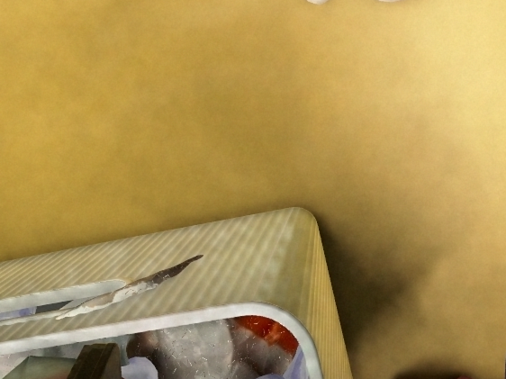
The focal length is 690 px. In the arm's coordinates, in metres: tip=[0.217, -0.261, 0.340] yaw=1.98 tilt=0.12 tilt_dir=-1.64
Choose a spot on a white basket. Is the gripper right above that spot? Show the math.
White basket: at (285, 264)
Spot straight below the gripper: (342, 133)
Gap right in the image ≈ -0.022 m
Gap up in the image ≈ -0.041 m
Image right, in the arm's axes = (cos(yaw), sin(yaw)) = (cos(1.98), sin(1.98)) = (-0.398, 0.917)
Image up, in the arm's axes = (-sin(yaw), cos(yaw)) = (-0.917, -0.398)
Move = gap right × image right + gap up × image up = -0.022 × (-0.398, 0.917) + (-0.041) × (-0.917, -0.398) = (0.046, -0.004) m
Goal = tip + move = (0.217, -0.261) + (0.046, -0.004) = (0.263, -0.265) m
Distance to move = √(0.046² + (-0.004)²) = 0.046 m
Lined up (within 0.02 m)? 0.046 ≥ 0.02, so no
